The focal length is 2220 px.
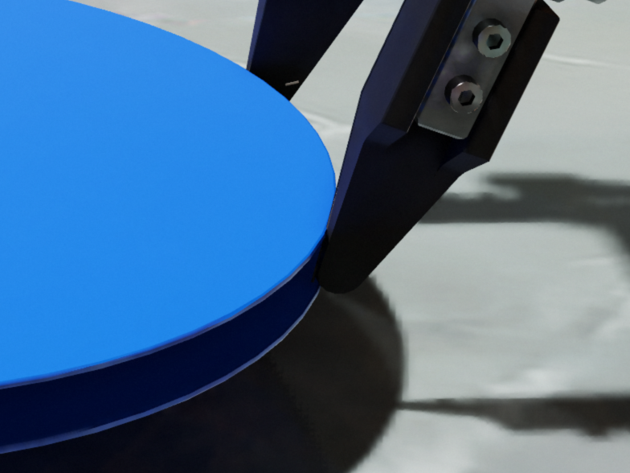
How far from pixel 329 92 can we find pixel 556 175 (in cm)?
6.2

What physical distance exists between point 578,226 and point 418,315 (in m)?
0.059

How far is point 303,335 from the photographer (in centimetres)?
40.6

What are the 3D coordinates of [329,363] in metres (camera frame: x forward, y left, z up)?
(0.397, -0.003, -0.023)

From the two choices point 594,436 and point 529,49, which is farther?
point 594,436

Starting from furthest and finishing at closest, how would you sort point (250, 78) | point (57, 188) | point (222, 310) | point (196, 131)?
point (250, 78) > point (196, 131) > point (57, 188) > point (222, 310)

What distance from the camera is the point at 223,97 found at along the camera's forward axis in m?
0.415

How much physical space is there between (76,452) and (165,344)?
0.144 feet

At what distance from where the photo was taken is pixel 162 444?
0.366m

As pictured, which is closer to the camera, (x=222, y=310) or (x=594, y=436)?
(x=222, y=310)

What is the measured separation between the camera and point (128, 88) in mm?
414

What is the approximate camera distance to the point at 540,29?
0.347m

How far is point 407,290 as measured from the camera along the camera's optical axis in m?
0.427

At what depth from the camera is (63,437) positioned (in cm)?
32.0

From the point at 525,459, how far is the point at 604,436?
0.018 metres

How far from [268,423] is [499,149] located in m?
0.139

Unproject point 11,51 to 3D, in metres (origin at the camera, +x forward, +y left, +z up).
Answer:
(0.425, 0.058, 0.035)

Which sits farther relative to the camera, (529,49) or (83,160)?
(83,160)

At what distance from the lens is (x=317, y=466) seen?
14.35 inches

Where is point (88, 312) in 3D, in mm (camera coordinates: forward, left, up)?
(332, 34, -11)

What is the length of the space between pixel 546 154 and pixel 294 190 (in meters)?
0.129

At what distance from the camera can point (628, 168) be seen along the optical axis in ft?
1.616

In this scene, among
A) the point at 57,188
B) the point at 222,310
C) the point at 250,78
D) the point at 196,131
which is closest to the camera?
the point at 222,310
